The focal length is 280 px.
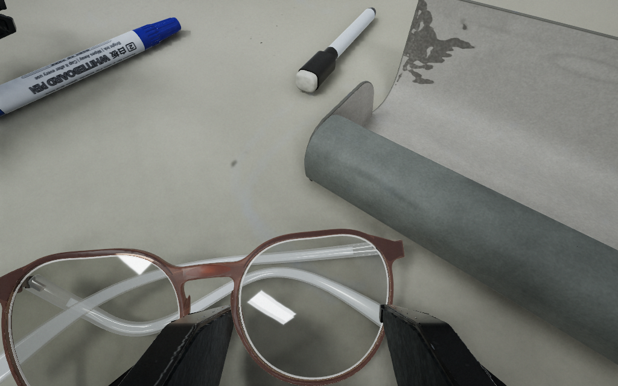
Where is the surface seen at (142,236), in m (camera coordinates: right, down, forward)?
(-0.071, 0.018, 0.120)

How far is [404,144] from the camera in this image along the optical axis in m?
0.145

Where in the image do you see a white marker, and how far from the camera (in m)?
(61, 78), 0.172 m

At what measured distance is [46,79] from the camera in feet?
0.549

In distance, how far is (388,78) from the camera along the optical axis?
0.183 m

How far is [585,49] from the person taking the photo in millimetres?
112

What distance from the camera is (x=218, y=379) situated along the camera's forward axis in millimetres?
76

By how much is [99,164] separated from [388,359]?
0.514 ft

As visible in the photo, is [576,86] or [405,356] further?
[576,86]

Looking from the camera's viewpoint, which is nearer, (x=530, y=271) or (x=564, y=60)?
(x=530, y=271)

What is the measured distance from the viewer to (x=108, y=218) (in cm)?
12.5

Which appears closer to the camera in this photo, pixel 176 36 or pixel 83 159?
pixel 83 159

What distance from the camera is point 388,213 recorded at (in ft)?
0.353

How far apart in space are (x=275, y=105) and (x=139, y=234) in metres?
0.099

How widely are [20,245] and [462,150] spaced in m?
0.204

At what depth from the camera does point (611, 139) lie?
0.404ft

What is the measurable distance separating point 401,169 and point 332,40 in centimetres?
15.2

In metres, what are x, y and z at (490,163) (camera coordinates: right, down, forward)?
(0.089, -0.014, 0.138)
